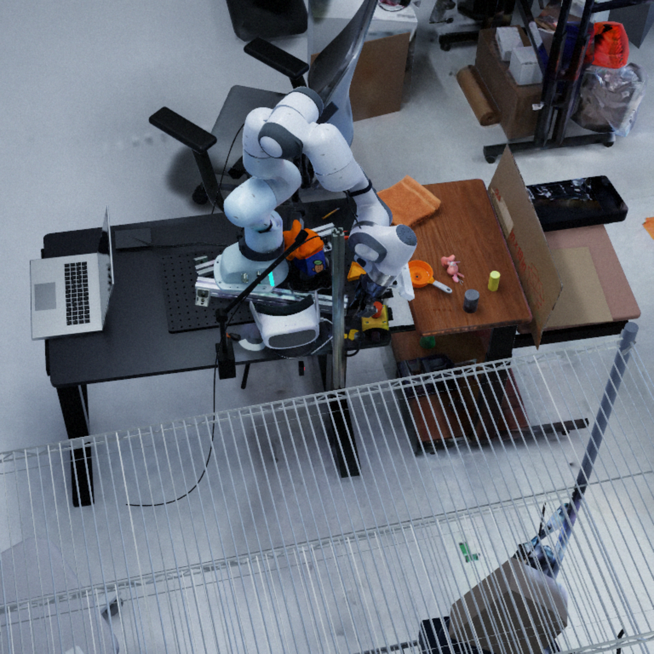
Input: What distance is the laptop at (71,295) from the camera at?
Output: 3.95 m
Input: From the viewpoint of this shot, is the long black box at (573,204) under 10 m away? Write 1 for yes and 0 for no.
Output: 1
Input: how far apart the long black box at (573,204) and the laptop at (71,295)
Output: 1.64 m
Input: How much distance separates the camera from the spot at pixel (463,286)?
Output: 3.98 m
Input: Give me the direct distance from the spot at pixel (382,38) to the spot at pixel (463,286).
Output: 1.63 m
